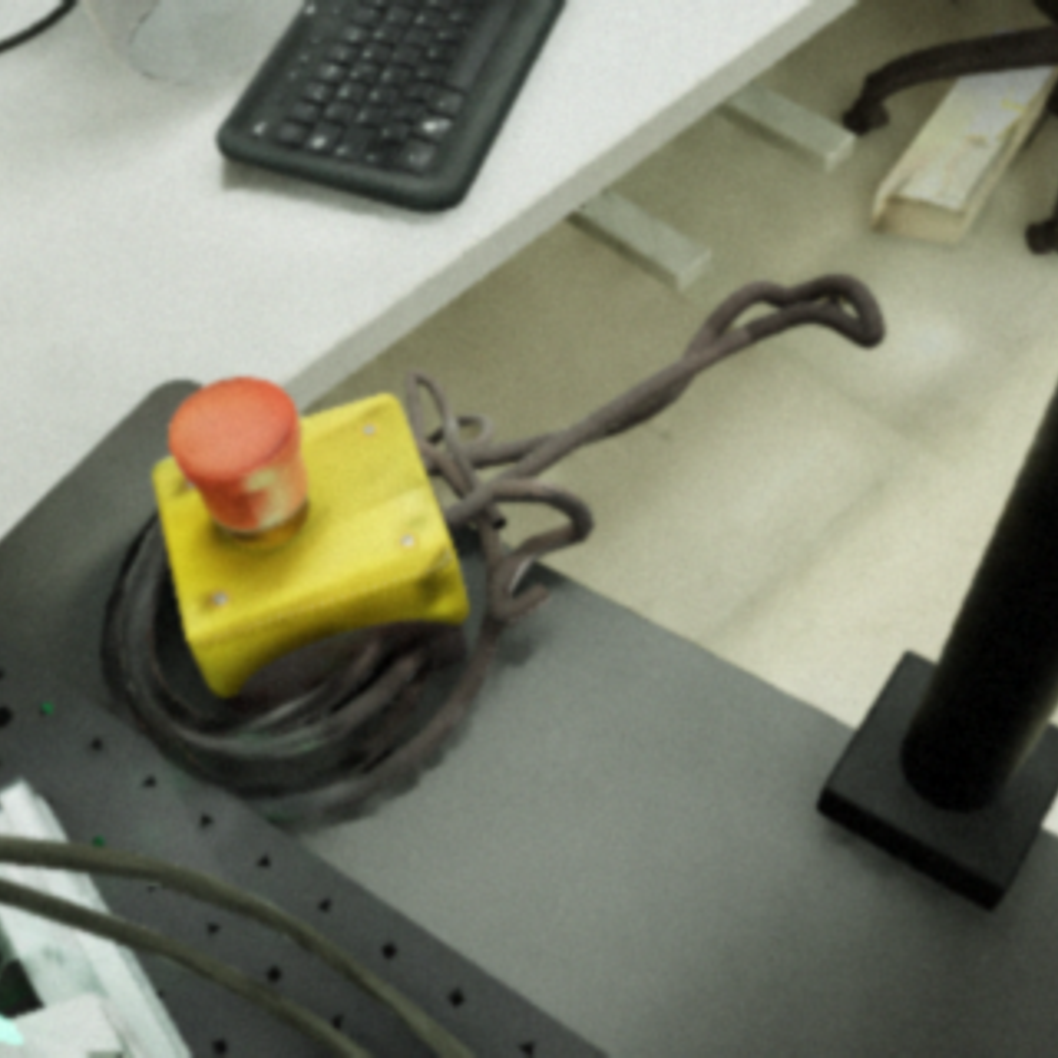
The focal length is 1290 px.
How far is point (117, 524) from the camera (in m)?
0.512
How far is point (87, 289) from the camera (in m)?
0.738
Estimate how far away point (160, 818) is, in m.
0.426
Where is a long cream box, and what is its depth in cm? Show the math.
Location: (914, 200)
Edge pixels: (926, 123), (1003, 171)
Span in pixels = sqrt((1003 - 926)^2 + (171 - 123)^2) = 91 px
Actual span: about 11.5 cm
Distance from the camera = focal length * actual span / span in pixels = 1290 * 11.5 / 91 = 163.0 cm
